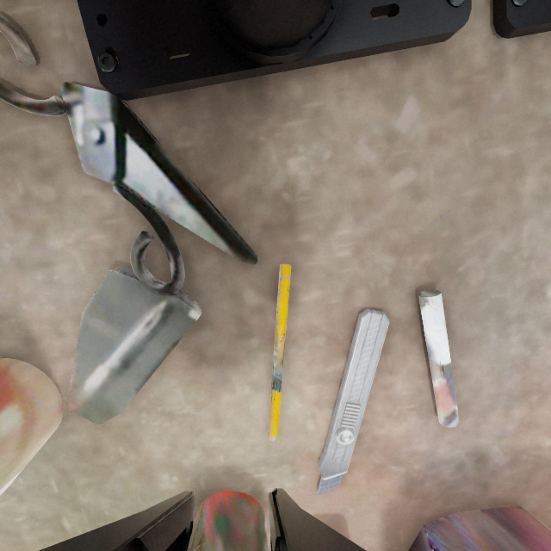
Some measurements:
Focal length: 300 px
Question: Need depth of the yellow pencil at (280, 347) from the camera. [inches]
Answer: Maybe 8.4 inches.

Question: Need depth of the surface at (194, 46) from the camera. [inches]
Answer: Maybe 6.3 inches.

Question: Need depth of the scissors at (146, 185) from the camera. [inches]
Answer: Maybe 7.3 inches.

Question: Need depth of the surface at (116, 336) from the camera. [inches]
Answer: Maybe 8.1 inches.

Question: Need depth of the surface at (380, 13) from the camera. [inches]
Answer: Maybe 6.4 inches.

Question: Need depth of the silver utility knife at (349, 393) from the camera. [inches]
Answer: Maybe 8.8 inches.

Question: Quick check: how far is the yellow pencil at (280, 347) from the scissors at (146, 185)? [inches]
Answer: Straight line: 5.4 inches.

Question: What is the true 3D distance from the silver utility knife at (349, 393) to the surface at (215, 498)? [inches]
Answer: It's about 5.6 inches.

